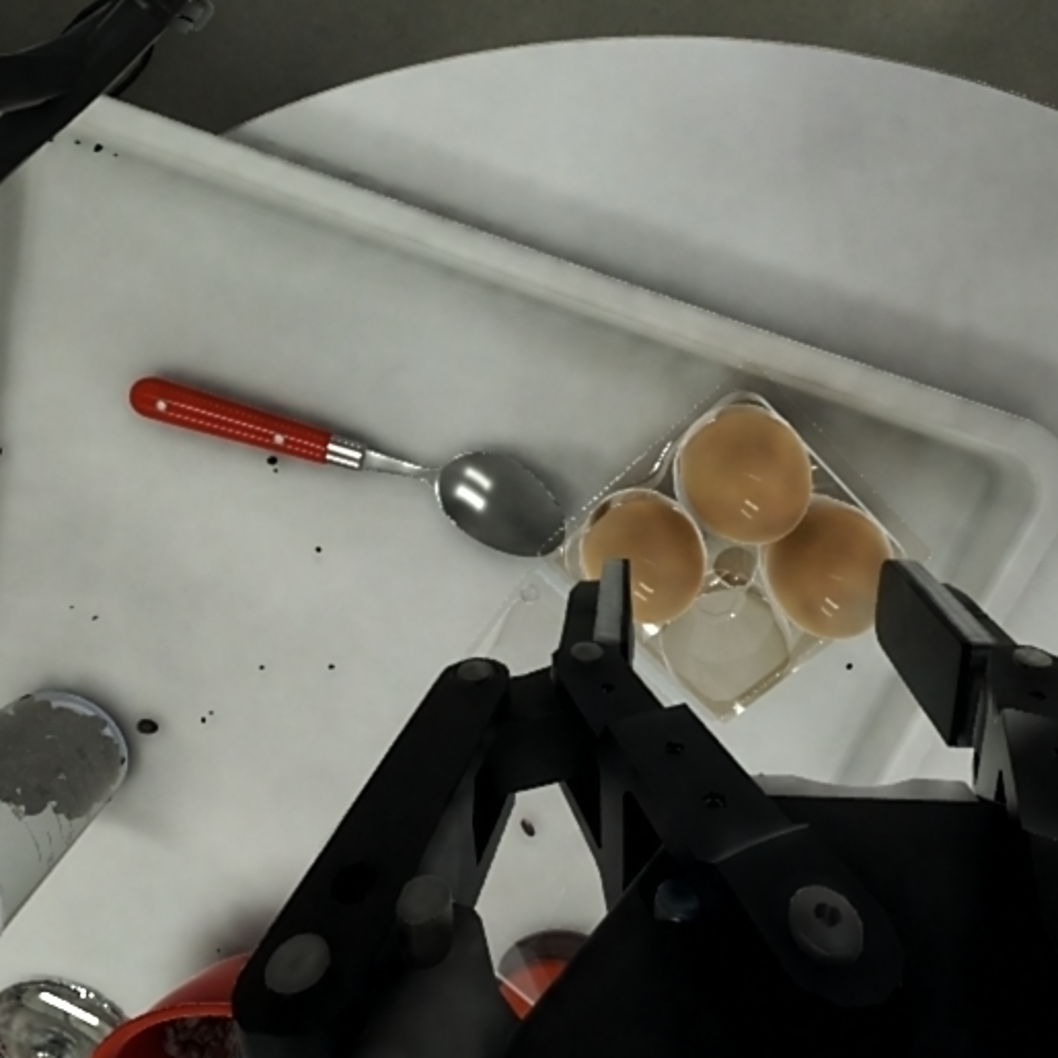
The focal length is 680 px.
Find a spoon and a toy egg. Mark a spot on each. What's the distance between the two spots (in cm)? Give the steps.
Spoon: pixel (518, 529), depth ≈ 28.3 cm
Toy egg: pixel (767, 475), depth ≈ 21.6 cm
Gap in the image plane ≈ 9.0 cm
Depth gap = 28.3 - 21.6 = 6.7 cm
Total distance = √(gap in the image plane² + depth gap²) = √(9.0² + 6.7²) = 11.2 cm
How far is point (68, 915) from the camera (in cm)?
37.3
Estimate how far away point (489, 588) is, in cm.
30.6
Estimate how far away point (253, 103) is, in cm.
94.3
